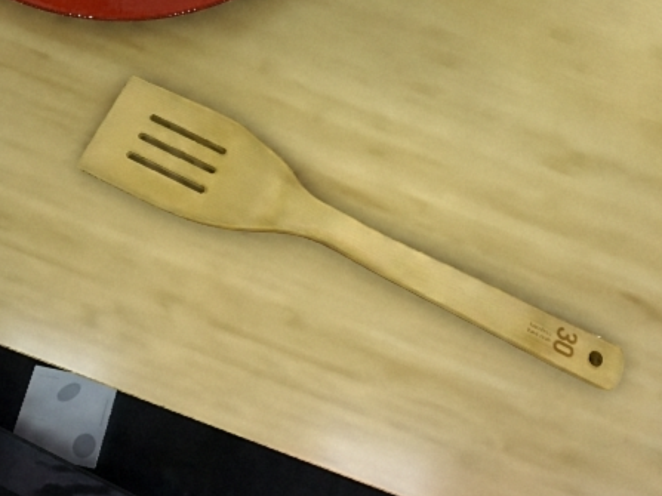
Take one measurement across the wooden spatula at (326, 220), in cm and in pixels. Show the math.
True span ≈ 29.6 cm
Endpoints: (102, 121), (623, 353)
Apparent span = √((623 - 102)² + (353 - 121)²) = 570 px
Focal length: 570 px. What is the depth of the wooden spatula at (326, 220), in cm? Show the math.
Depth = focal length × true span / apparent span = 570 × 29.6 / 570 = 29.6 cm
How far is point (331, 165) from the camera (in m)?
0.32
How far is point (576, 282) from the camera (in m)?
0.31
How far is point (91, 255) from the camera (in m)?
0.28
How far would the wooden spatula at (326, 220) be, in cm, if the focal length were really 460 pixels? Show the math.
Depth = focal length × true span / apparent span = 460 × 29.6 / 570 = 23.9 cm
